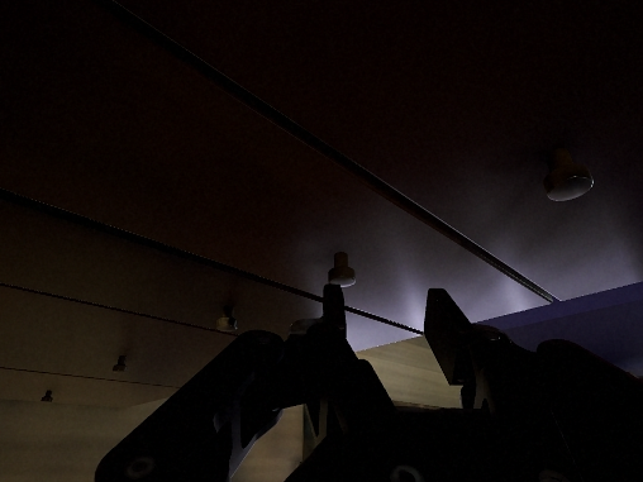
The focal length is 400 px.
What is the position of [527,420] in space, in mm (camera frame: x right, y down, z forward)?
(42, 37, 82)

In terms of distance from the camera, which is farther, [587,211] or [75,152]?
[587,211]

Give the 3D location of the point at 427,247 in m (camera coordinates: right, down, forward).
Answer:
(0.058, 0.003, 0.218)

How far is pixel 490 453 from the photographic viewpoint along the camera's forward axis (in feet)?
0.267

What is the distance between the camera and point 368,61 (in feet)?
0.381

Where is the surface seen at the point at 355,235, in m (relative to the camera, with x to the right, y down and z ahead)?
(0.017, -0.003, 0.206)

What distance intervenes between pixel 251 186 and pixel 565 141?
0.122 m

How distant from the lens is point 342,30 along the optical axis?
0.353 ft

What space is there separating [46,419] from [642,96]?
94.5cm

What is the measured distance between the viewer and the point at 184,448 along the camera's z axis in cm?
7.7

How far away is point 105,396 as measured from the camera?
68.2cm

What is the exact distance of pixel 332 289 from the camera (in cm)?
15.7

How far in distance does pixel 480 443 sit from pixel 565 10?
109 millimetres

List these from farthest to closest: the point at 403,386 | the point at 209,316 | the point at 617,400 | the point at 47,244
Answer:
the point at 403,386 > the point at 209,316 > the point at 47,244 > the point at 617,400

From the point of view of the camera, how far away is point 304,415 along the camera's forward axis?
3.740ft

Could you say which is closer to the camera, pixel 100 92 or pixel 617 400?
pixel 617 400

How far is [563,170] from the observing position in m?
0.141

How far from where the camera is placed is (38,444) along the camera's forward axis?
0.715m

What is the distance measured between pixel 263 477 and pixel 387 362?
2.179 ft

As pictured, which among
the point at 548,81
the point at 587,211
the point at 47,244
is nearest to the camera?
the point at 548,81

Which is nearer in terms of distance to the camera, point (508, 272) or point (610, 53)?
point (610, 53)

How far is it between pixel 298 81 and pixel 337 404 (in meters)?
0.093

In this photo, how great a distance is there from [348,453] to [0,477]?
877 mm
